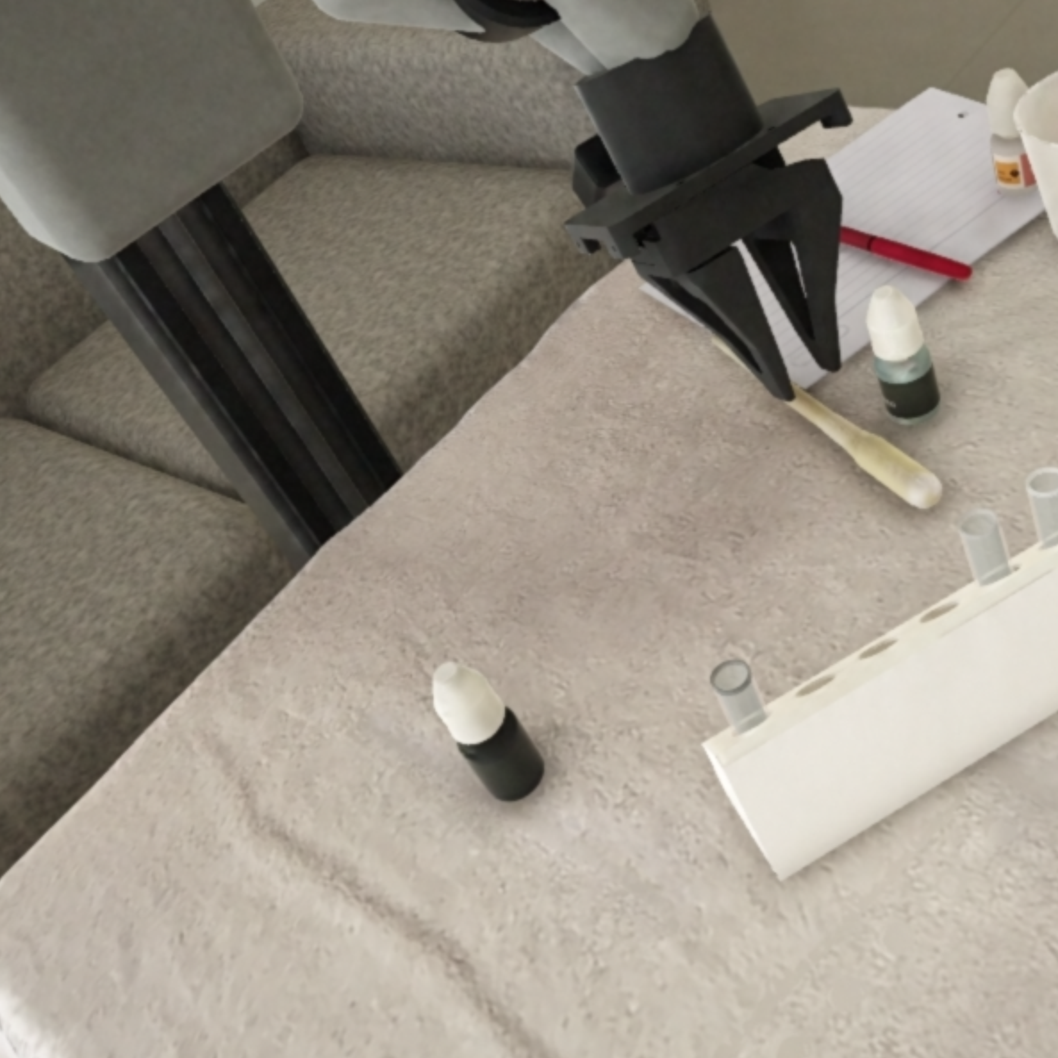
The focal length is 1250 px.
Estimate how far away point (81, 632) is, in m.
1.196
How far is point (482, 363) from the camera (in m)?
1.441
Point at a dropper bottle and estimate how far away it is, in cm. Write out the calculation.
Pixel: (914, 398)
Opposite edges: (881, 395), (936, 379)
Apparent span = sqrt((936 - 881)^2 + (395 - 379)^2) = 57 px
Real span ≈ 2.2 cm
Distance = focal length * real span / apparent span = 1250 * 2.2 / 57 = 48.2 cm
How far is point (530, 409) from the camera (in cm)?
59.3
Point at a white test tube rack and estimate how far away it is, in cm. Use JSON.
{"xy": [1035, 653], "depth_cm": 36.3}
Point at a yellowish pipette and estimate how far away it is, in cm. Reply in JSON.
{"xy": [891, 459], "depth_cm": 46.6}
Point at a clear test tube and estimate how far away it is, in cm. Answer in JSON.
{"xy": [976, 539], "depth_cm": 35.3}
